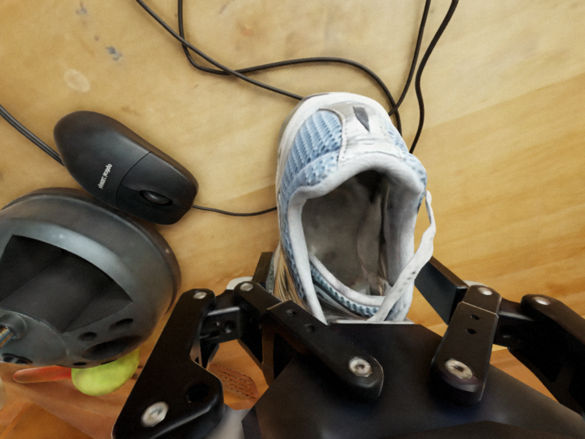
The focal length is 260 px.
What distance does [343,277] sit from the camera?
24.6cm

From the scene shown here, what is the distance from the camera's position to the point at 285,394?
0.217 feet

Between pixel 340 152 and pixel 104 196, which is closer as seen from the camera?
pixel 340 152

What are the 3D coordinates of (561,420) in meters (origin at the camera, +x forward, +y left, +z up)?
(0.061, -0.064, -0.048)

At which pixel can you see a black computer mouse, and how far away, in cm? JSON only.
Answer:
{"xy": [92, 138], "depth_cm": 17.3}

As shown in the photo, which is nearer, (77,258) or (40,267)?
(40,267)

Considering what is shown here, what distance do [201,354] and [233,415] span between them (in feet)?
0.138

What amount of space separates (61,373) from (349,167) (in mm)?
440

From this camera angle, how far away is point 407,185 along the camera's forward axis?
0.339ft

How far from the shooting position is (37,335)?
0.598 feet

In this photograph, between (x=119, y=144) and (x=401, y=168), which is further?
(x=119, y=144)

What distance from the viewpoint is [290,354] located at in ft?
0.314

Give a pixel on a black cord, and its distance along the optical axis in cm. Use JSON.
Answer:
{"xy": [23, 129], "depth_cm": 18.4}

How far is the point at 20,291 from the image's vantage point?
18.5cm

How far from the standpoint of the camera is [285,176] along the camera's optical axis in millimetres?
146

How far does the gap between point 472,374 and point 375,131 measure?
0.089 metres

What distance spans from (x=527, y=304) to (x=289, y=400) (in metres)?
0.102

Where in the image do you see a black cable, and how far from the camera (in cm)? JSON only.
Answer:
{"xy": [205, 56], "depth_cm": 16.7}

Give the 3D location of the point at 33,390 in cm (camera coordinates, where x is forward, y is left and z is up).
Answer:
(35.0, 35.5, -23.4)

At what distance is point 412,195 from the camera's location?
11.2cm
